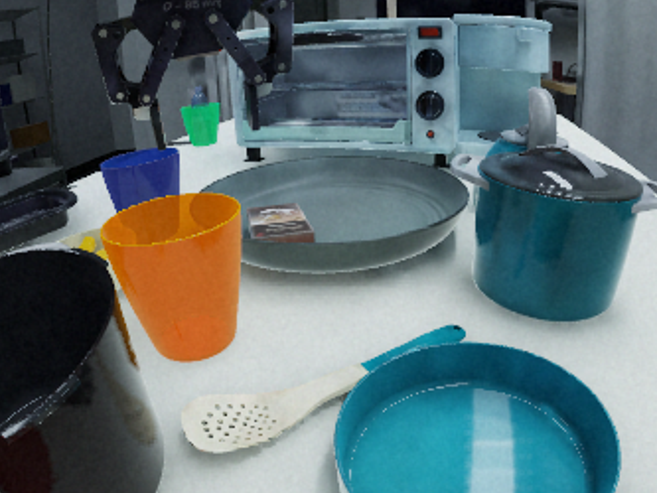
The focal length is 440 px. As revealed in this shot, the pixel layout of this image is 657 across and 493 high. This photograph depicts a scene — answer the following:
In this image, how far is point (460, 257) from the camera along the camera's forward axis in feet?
1.13

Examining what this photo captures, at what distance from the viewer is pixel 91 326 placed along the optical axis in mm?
179

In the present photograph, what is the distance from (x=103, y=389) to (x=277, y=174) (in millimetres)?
404

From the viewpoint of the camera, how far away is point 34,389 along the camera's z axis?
186mm

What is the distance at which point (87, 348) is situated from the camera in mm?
186

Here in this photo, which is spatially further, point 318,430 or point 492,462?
point 318,430

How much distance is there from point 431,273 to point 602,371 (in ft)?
0.48

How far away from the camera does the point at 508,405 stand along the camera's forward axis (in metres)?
0.19

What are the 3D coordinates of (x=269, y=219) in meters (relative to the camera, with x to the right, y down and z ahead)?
(-0.049, -0.022, 0.366)

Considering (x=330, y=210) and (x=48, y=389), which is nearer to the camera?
(x=48, y=389)

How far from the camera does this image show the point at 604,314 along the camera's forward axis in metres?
0.26

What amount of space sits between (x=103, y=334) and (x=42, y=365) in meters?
0.11

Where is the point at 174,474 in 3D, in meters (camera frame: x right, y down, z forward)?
(-0.066, 0.098, 0.166)

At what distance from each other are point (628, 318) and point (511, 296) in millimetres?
89

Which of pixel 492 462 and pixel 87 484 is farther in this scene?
pixel 492 462

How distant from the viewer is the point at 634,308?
0.26m

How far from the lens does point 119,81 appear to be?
267 mm
